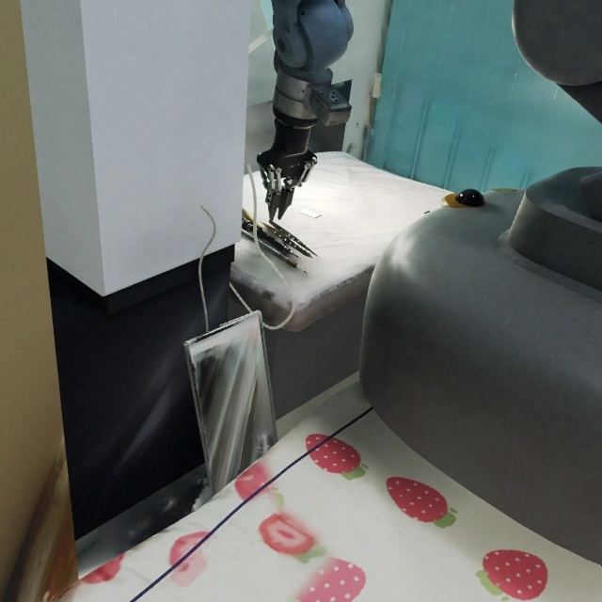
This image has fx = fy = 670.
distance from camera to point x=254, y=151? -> 133.7 cm
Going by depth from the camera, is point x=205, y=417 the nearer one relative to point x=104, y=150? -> nope
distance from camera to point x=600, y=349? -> 65.1 cm
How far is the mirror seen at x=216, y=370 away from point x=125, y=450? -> 14.7 cm
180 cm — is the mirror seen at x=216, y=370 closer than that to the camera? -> yep
